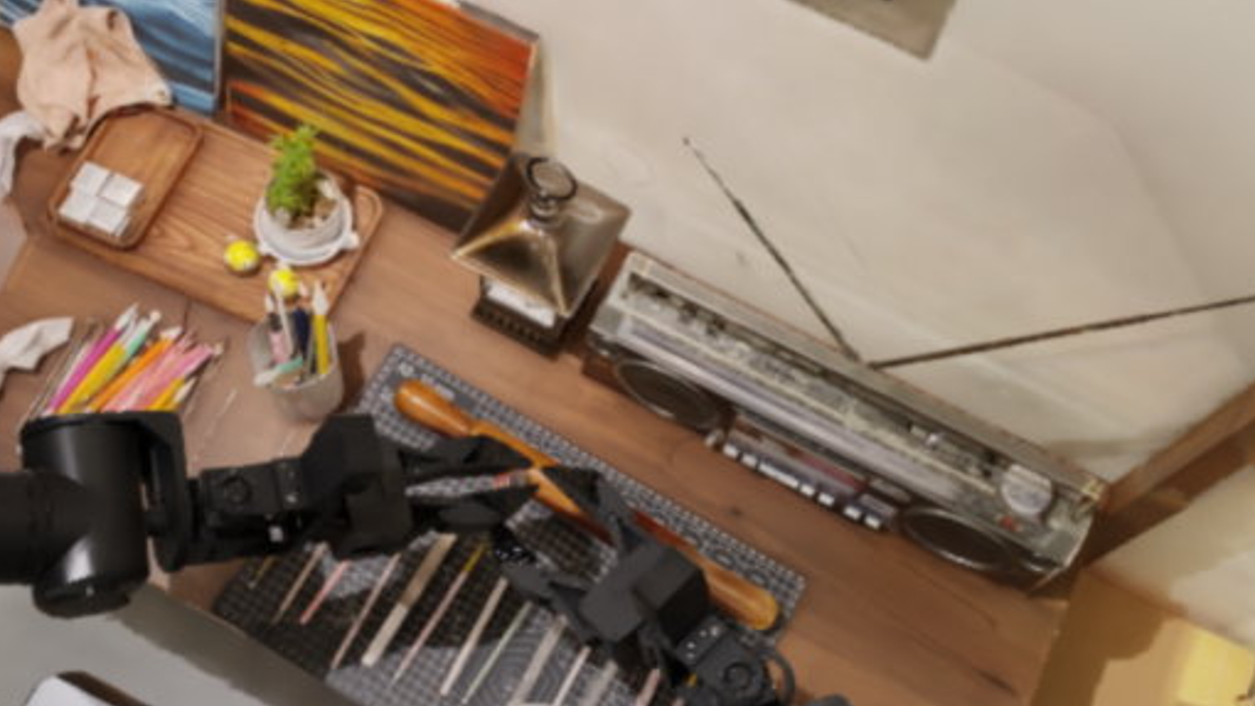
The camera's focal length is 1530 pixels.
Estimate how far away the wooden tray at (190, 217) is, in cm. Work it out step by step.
Real size ≈ 17.7 cm
Edge pixels: (152, 281), (220, 125)
Size in the image = √((220 − 152)² + (281 − 125)²) = 170 px
Depth = focal length × real size ÷ size in the image = 1530 × 17.7 ÷ 170 = 159.3 cm
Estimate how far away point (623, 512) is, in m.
1.217
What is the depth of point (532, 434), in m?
1.452
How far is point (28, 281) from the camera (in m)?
1.477
